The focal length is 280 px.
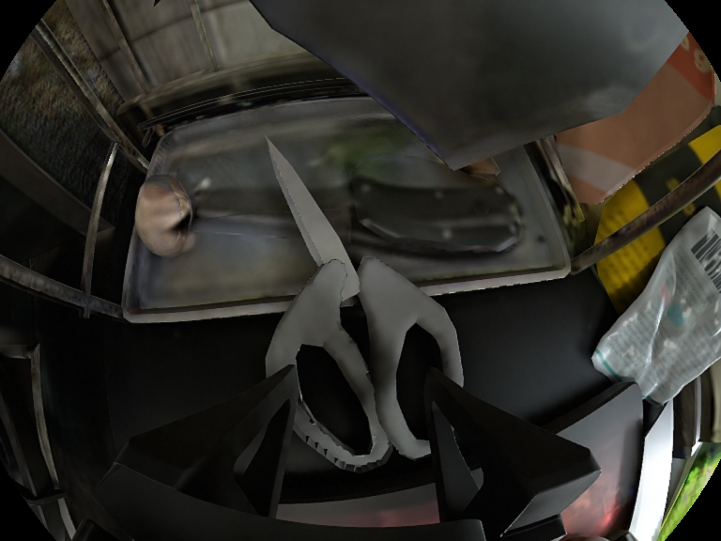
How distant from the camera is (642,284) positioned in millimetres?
127

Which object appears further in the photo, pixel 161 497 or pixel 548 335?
pixel 548 335

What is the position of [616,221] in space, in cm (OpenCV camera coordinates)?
(17.8, -3.4, 13.6)

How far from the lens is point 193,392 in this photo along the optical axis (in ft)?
0.427

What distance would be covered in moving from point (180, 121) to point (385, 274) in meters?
0.216

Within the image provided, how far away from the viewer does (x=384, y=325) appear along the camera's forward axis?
0.128 meters

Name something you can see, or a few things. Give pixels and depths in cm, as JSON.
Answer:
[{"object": "scissors", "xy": [396, 304], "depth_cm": 13.1}, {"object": "dark grey handle", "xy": [446, 216], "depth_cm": 16.1}, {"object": "garlic bulb", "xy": [158, 205], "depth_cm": 13.7}]

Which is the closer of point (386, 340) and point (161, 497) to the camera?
point (161, 497)

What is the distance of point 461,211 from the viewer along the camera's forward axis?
6.51 inches

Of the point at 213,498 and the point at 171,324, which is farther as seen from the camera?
the point at 171,324

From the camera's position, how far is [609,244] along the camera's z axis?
0.395 feet

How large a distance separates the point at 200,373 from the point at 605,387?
0.884ft

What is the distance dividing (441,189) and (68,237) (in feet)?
1.024

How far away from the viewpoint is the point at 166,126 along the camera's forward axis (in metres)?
0.181

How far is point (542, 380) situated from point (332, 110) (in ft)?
0.777

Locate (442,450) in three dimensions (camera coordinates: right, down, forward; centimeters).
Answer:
(2.9, 6.4, 8.3)

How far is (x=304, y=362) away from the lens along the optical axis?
13.9cm

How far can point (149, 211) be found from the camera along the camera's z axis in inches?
5.30
